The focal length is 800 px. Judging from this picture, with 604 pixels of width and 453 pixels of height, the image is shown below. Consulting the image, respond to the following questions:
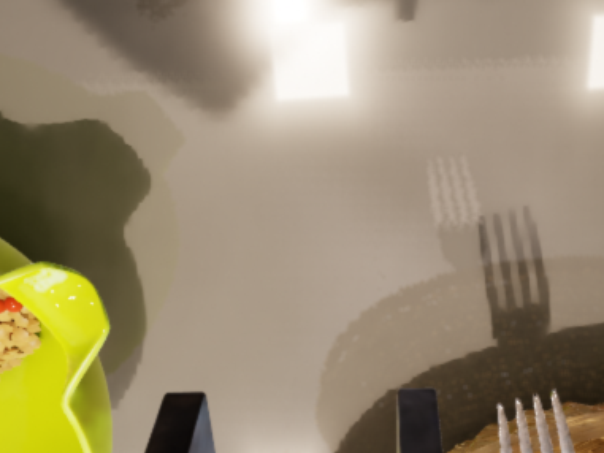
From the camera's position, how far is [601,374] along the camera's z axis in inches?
13.95

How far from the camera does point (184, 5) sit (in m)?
0.283

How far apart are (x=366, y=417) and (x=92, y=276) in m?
0.139

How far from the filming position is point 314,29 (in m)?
0.285

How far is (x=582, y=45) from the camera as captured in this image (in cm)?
28.4

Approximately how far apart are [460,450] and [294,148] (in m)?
0.159

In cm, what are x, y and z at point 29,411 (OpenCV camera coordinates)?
(-11.7, 8.0, 35.3)

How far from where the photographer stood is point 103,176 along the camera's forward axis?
1.031ft

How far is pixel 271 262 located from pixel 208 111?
0.223 feet

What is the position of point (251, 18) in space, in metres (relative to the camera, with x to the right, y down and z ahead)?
(-0.017, -0.072, 0.284)

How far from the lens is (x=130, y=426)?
37.4cm

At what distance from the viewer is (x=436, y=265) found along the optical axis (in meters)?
0.329

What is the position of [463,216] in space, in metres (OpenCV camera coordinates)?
(0.066, -0.004, 0.318)

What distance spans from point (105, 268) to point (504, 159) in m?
0.167

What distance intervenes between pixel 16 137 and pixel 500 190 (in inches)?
7.28

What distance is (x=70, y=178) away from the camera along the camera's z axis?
12.40 inches

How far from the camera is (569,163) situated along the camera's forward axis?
306mm
